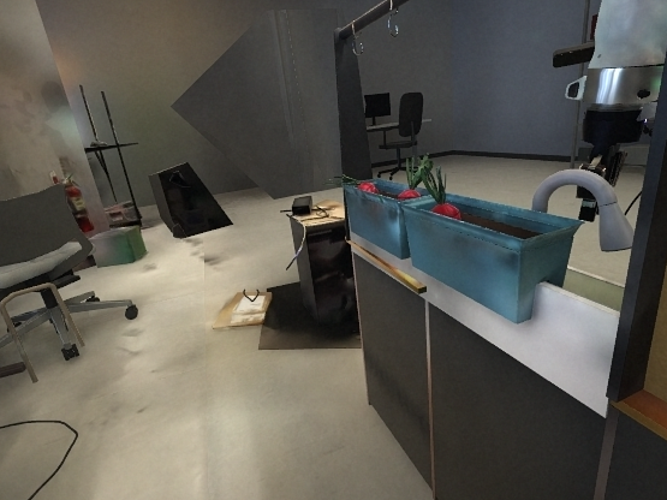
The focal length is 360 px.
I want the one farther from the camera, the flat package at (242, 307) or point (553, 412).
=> flat package at (242, 307)
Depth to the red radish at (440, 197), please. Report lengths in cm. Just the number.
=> 57.1
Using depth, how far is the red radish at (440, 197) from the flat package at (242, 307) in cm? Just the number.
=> 154.4
